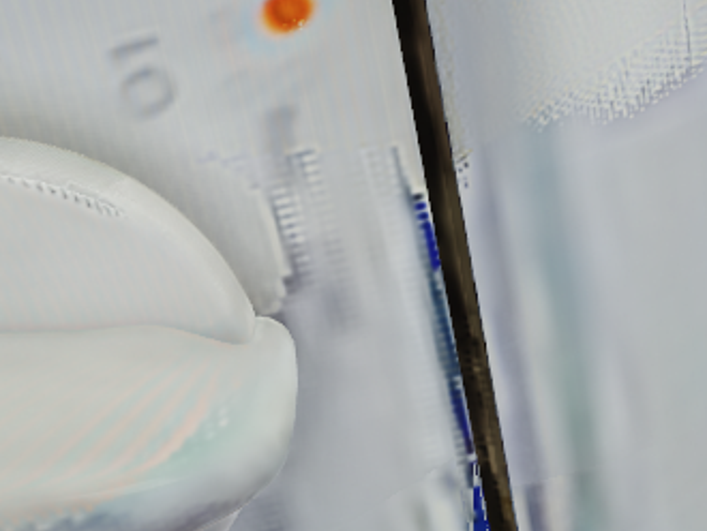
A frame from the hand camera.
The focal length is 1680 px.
<question>How far is pixel [114, 187] from me, looking through this camera? Round it. Don't use digits.</question>
<answer>Thirteen centimetres</answer>
<question>How far is pixel [121, 277] from me, looking through this camera? Round it. Don't use digits.</question>
<answer>Fourteen centimetres</answer>
<question>How far is pixel [193, 225] from me, looking through this camera? Round it. Don't use digits.</question>
<answer>Fourteen centimetres</answer>
